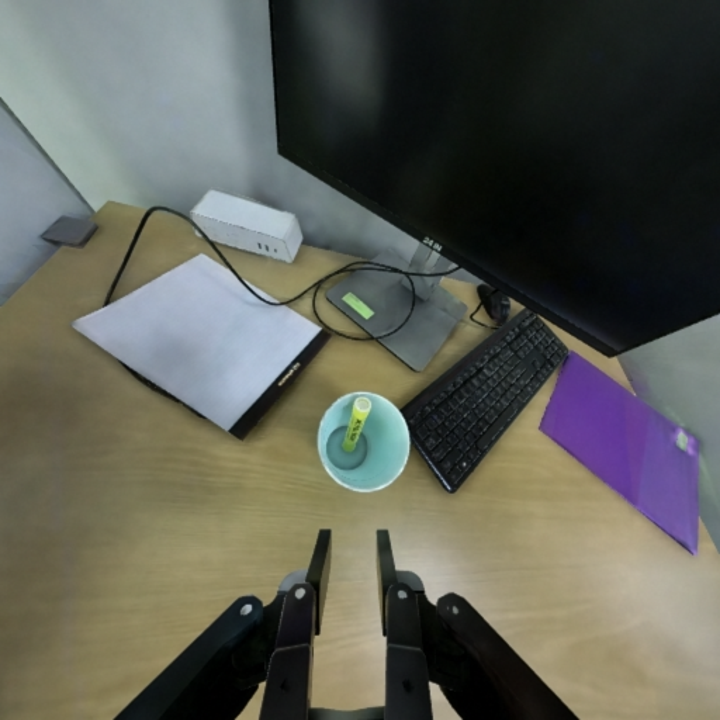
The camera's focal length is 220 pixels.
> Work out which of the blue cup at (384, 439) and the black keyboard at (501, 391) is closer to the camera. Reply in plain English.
I'd say the blue cup.
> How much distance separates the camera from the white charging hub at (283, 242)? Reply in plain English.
Estimated at 41.4 cm.
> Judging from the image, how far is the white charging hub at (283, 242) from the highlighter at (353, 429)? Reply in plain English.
Estimated: 36.3 cm.
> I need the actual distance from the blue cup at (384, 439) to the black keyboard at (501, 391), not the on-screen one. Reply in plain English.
That's roughly 26.1 cm.
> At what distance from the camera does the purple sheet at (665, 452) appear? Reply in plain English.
It's 43.6 cm away.
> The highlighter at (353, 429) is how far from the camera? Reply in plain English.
About 26.7 cm from the camera.
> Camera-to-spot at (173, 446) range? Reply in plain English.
That's 28.6 cm.
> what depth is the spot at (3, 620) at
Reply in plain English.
20.3 cm or so.
